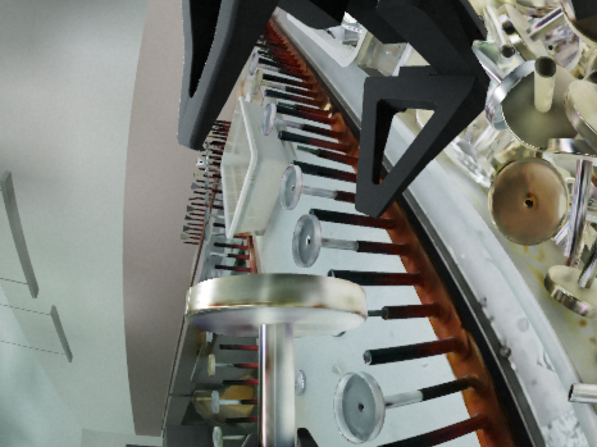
- Is the peg rack @ (466, 368) inside 20cm of the manipulator's finger tips? Return a boolean.
- false
